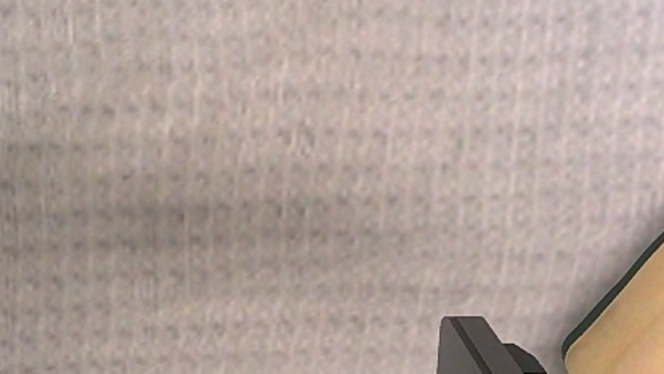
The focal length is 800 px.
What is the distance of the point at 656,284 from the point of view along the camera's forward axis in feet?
0.859

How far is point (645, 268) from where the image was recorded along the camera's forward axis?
27.2cm

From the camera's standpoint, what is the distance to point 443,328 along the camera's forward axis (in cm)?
15.4

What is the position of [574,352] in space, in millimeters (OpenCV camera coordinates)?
(77, 53, 274)

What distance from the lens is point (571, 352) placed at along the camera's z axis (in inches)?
10.88

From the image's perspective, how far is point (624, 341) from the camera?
258 millimetres

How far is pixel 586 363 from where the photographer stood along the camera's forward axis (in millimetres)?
265

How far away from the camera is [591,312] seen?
28.3 cm

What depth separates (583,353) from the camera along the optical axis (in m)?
0.269

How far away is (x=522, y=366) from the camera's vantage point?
14.4 centimetres
